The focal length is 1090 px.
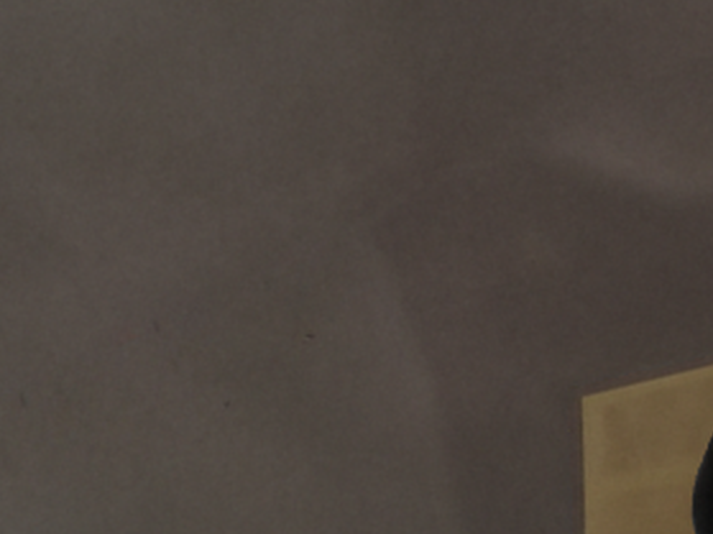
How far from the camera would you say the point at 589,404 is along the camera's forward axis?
168.7 cm

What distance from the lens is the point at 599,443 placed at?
1746 millimetres

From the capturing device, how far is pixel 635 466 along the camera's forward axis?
1.798 m

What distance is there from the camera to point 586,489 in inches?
71.23

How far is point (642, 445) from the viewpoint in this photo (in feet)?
5.811
